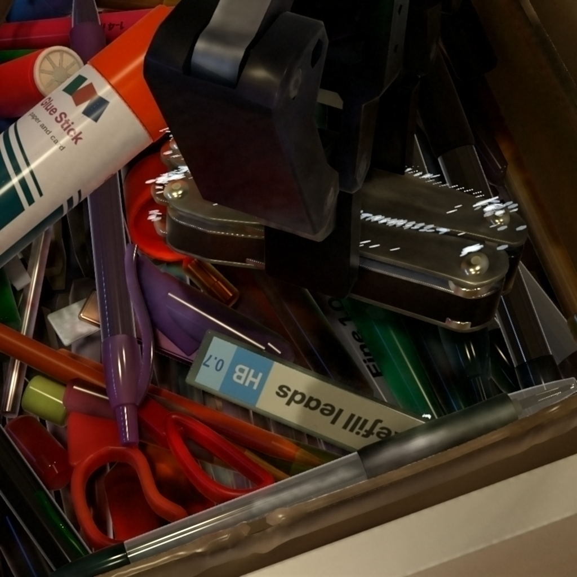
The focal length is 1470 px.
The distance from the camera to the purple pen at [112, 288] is 0.389 m.
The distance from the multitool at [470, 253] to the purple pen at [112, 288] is 0.100 m.
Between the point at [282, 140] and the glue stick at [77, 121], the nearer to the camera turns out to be the point at [282, 140].
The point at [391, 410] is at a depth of 0.378 m.
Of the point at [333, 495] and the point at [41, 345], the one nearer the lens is the point at [333, 495].
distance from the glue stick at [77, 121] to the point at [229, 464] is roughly 0.096 m
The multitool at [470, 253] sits 0.345 m from the camera.
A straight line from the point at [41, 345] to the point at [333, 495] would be 0.108 m long.
